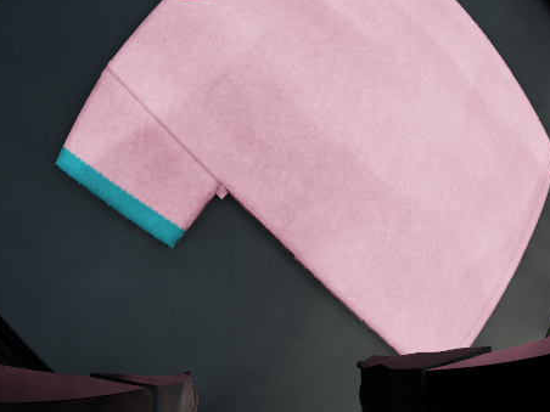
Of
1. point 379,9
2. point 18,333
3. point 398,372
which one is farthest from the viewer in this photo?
point 379,9

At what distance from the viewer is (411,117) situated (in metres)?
0.230

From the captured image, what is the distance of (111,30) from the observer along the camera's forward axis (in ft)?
0.600

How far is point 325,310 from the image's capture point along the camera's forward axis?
0.218m

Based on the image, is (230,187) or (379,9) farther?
(379,9)

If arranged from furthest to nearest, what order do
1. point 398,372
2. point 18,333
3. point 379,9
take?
point 379,9 → point 18,333 → point 398,372

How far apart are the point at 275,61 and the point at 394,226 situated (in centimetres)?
14.9

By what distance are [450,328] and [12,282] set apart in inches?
14.11

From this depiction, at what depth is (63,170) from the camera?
0.569ft

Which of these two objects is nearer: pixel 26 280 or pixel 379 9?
pixel 26 280

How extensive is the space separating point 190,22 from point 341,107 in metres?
0.125

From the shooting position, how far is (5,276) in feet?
0.543

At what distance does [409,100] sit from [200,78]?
0.538ft

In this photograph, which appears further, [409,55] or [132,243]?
[409,55]

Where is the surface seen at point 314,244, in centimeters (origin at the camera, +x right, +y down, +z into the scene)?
(2.7, 2.6, 21.1)

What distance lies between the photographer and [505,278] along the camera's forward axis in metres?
0.259

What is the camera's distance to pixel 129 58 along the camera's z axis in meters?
0.182

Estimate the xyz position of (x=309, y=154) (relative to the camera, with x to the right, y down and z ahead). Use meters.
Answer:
(0.024, -0.034, 0.210)

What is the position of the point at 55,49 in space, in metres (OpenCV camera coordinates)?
(-0.163, -0.116, 0.173)

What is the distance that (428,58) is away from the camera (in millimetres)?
236

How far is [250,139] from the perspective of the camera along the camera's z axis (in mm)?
201

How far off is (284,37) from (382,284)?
19.7cm

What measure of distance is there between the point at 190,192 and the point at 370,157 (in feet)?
0.422
